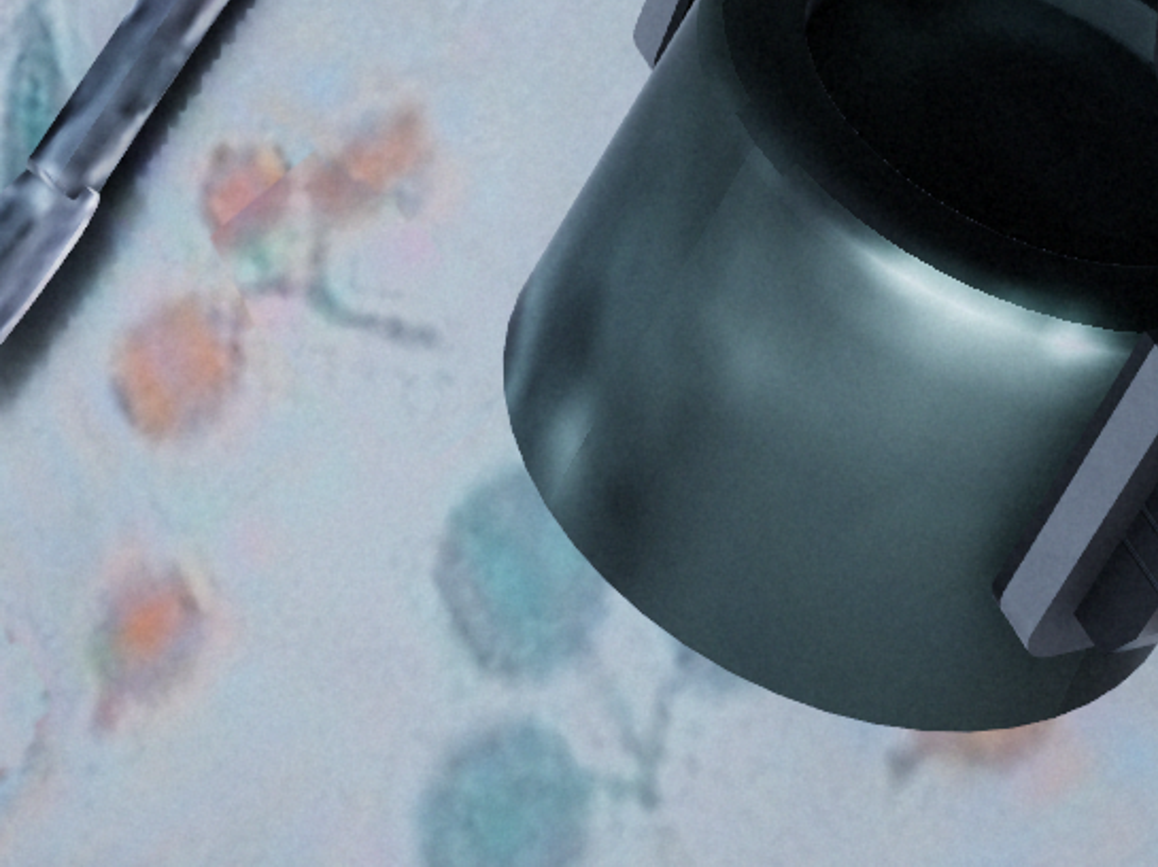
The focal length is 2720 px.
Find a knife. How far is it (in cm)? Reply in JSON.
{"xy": [73, 154], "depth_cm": 46.6}
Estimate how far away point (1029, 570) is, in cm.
24.5
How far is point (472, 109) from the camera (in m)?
0.455
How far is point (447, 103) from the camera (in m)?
0.457
